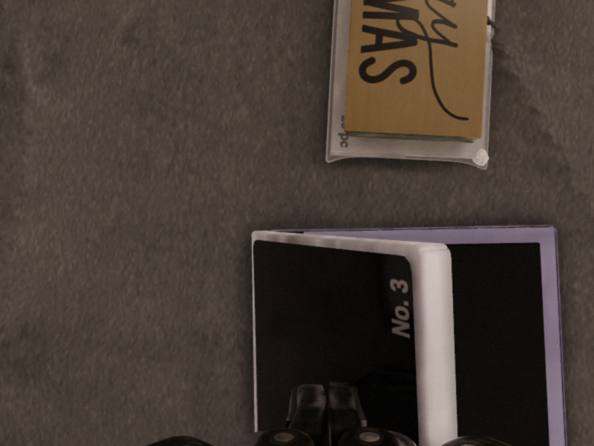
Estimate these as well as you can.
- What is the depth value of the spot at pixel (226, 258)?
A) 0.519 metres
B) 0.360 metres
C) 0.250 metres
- C) 0.250 metres
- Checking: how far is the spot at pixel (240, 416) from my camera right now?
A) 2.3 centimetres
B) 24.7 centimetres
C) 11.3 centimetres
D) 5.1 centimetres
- B) 24.7 centimetres
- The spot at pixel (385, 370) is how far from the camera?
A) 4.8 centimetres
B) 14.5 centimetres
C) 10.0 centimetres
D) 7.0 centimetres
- B) 14.5 centimetres
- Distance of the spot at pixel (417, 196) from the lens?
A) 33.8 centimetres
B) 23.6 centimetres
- B) 23.6 centimetres
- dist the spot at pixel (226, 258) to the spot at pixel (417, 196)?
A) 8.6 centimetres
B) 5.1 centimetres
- A) 8.6 centimetres
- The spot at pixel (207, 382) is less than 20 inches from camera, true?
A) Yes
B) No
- A) Yes
